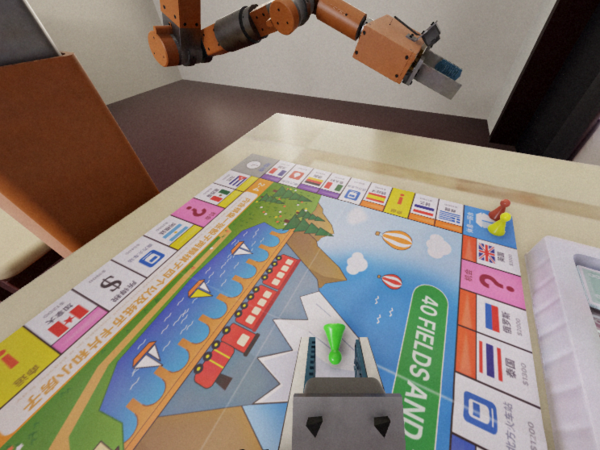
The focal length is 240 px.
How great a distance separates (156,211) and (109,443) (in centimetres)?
22.7

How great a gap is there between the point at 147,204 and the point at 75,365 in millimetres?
190

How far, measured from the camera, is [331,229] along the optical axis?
0.270m

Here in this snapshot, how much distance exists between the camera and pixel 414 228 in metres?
0.259

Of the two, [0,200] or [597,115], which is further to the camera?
[597,115]

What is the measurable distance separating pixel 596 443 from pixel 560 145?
141.6 cm

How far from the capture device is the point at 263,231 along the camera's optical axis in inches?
11.00

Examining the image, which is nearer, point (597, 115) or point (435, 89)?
point (435, 89)

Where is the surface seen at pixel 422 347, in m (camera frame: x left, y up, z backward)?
(-0.097, -0.094, -0.175)

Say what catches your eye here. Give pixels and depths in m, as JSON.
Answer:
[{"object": "green pawn", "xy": [329, 329], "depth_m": 0.179}]

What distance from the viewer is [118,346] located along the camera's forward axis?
20.6 cm

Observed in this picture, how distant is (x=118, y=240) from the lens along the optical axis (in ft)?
0.960

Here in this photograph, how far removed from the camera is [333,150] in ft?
1.318

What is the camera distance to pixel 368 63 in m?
0.364

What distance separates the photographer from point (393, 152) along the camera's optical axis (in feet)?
1.255

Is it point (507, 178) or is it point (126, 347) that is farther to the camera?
point (507, 178)

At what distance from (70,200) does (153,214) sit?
4.23 inches

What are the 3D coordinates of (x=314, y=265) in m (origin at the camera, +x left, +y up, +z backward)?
(-0.019, -0.039, -0.238)
